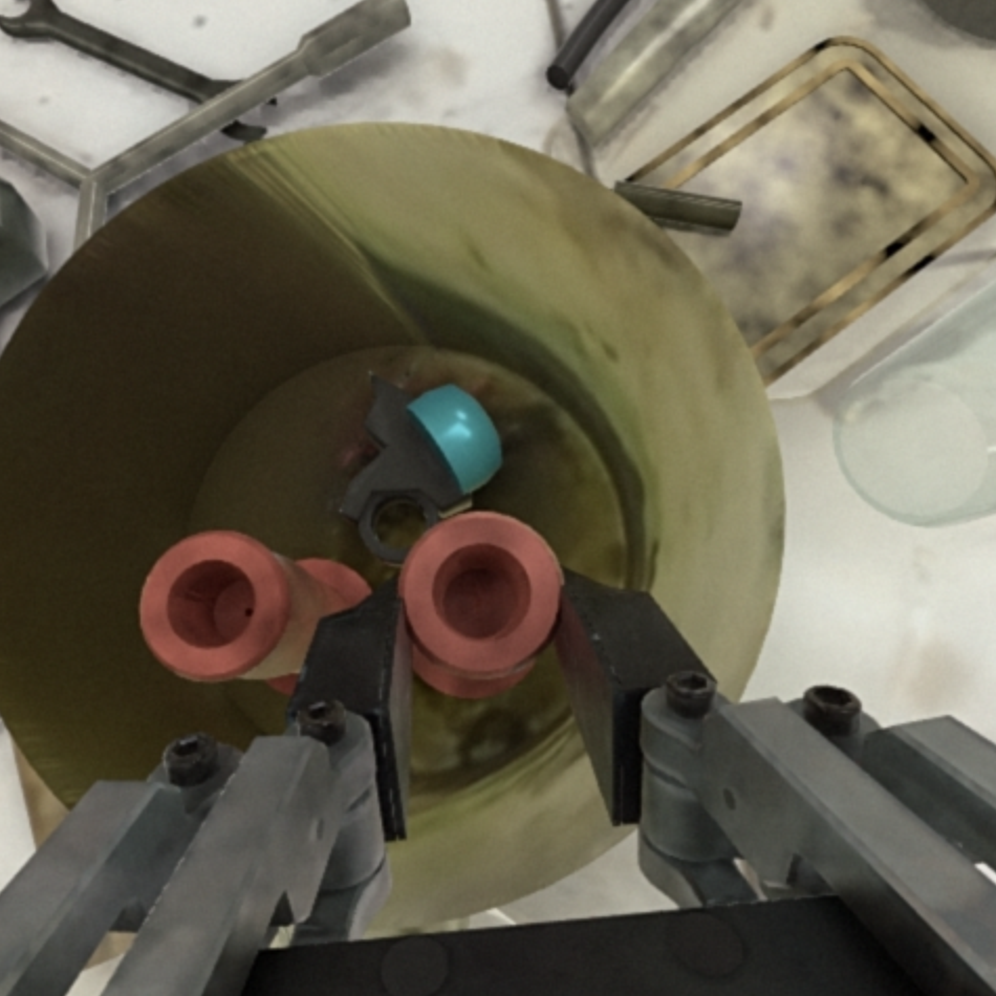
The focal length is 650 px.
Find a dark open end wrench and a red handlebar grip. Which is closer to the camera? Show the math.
Dark open end wrench: at (149, 66), depth ~ 25.0 cm
Red handlebar grip: at (483, 592), depth ~ 13.2 cm
Compare the depths: 13.2 < 25.0
Answer: red handlebar grip
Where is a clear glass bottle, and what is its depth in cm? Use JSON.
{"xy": [938, 414], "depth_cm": 17.0}
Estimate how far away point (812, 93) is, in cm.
24.3
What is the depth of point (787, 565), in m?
0.213
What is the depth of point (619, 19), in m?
0.254
